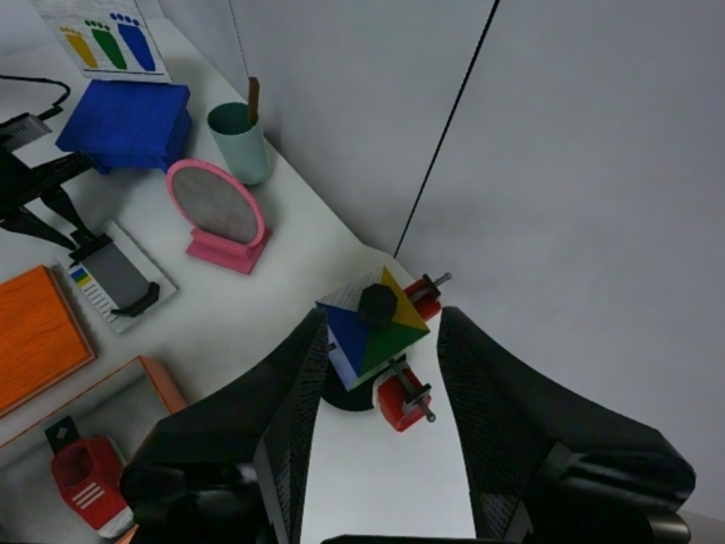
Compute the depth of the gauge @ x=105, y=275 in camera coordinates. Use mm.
about 402 millimeters

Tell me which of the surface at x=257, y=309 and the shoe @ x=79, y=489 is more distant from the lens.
the surface at x=257, y=309

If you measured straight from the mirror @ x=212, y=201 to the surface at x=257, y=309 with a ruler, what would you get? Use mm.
about 155 millimeters

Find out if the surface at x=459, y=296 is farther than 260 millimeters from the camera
yep

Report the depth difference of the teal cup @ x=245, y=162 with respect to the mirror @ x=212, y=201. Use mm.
about 70 millimeters

